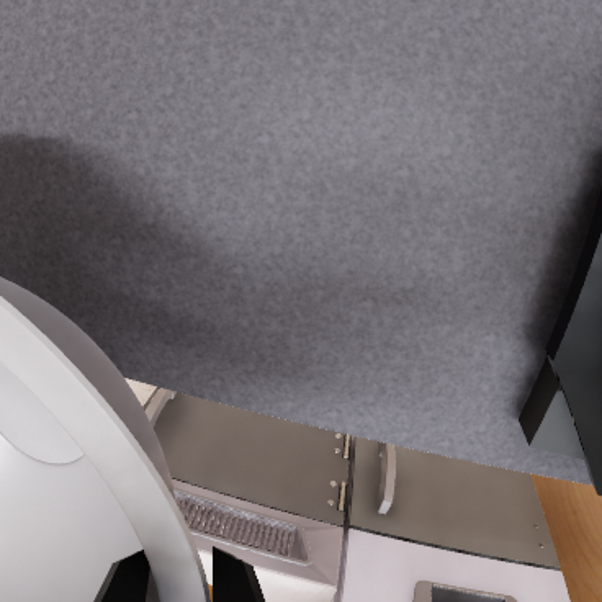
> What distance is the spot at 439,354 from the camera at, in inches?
roughly 7.3 in
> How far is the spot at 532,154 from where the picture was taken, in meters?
roughly 0.159 m
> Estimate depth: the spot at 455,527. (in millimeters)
roughly 530 mm
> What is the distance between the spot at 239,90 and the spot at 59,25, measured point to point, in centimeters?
roughly 7.0 cm
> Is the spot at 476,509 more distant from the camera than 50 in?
no
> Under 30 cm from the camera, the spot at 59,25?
yes
